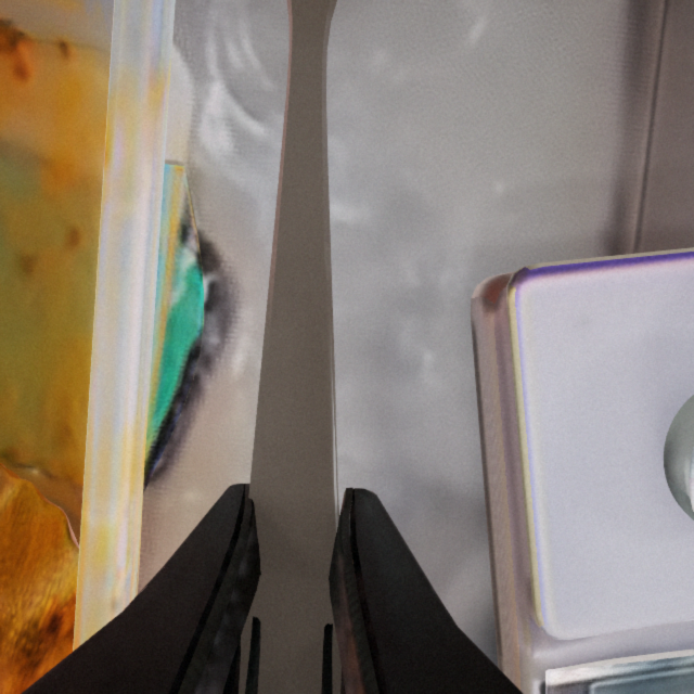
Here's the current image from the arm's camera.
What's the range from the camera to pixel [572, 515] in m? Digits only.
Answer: 0.288
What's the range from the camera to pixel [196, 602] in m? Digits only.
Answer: 0.066
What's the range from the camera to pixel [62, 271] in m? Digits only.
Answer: 0.297
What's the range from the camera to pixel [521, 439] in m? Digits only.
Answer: 0.287
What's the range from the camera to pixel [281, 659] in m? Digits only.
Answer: 0.090
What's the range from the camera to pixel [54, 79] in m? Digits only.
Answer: 0.293
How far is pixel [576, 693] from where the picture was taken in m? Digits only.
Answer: 0.302
